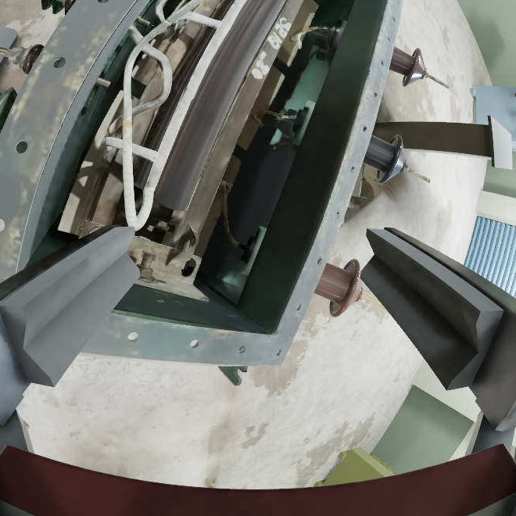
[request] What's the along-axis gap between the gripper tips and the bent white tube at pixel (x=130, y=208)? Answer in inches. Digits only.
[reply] 7.3
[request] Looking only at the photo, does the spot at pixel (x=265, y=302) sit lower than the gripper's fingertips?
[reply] yes
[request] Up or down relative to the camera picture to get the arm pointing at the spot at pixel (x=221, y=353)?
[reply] down
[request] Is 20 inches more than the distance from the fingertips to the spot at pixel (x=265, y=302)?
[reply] yes
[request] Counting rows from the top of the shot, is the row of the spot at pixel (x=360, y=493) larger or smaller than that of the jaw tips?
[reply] larger
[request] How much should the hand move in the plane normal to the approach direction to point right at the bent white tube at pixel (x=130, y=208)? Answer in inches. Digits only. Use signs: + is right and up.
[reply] [-5.0, -0.6]
